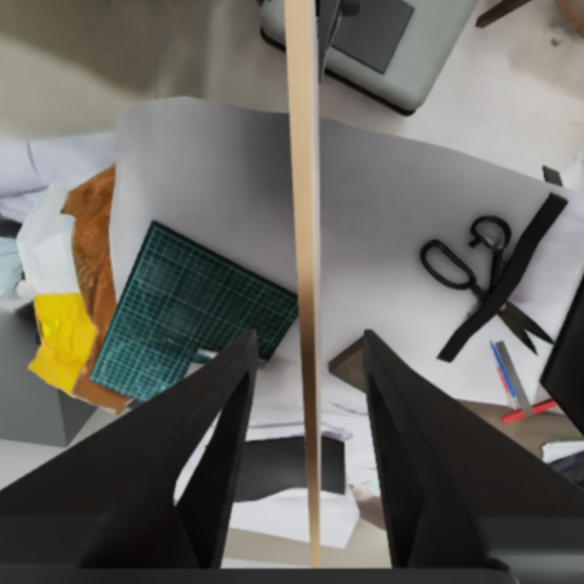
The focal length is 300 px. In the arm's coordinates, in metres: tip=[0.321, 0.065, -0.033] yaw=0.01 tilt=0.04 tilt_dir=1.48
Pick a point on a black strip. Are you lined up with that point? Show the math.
Black strip: pixel (527, 240)
Going straight down, the gripper lands at: (310, 335)
Offset right in the picture ≈ 0.260 m
Offset up in the picture ≈ -0.058 m (as if seen from straight overhead; perspective puts the point's pixel above the landing spot)
Picture right, in the arm's axes = (cos(yaw), sin(yaw)) = (cos(0.01), sin(0.01)) = (1.000, 0.010)
Picture up, in the arm's axes = (-sin(yaw), cos(yaw)) = (-0.010, 1.000)
Move = offset right * picture right + offset up * picture up = 0.260 * (1.000, 0.010) + (-0.058) * (-0.010, 1.000) = (0.261, -0.055) m
Target = tip + move = (0.321, 0.065) + (0.261, -0.055) = (0.582, 0.010) m
Length of the move = sqrt(0.261^2 + (-0.055)^2) = 0.267 m
Lined up (within 0.02 m)? 0.267 >= 0.02, so no
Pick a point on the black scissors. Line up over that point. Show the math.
Black scissors: pixel (504, 238)
Going straight down, the gripper lands at: (310, 335)
Offset right in the picture ≈ 0.228 m
Offset up in the picture ≈ -0.054 m (as if seen from straight overhead; perspective puts the point's pixel above the landing spot)
Picture right, in the arm's axes = (cos(yaw), sin(yaw)) = (cos(0.01), sin(0.01)) = (1.000, 0.010)
Picture up, in the arm's axes = (-sin(yaw), cos(yaw)) = (-0.010, 1.000)
Move = offset right * picture right + offset up * picture up = 0.228 * (1.000, 0.010) + (-0.054) * (-0.010, 1.000) = (0.229, -0.052) m
Target = tip + move = (0.321, 0.065) + (0.229, -0.052) = (0.550, 0.013) m
Length of the move = sqrt(0.229^2 + (-0.052)^2) = 0.235 m
Lined up before moving (within 0.02 m)? 0.235 >= 0.02, so no
